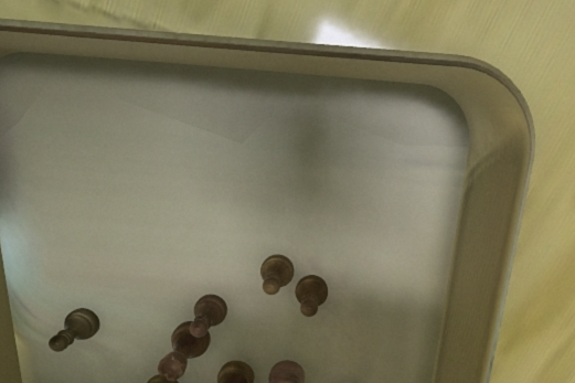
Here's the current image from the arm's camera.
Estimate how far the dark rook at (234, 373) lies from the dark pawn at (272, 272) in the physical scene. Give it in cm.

About 4.9 cm.

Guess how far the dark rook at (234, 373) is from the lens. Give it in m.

About 0.178 m.

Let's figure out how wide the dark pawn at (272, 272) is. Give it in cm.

About 1.2 cm.

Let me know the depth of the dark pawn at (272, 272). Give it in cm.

About 16.2 cm.

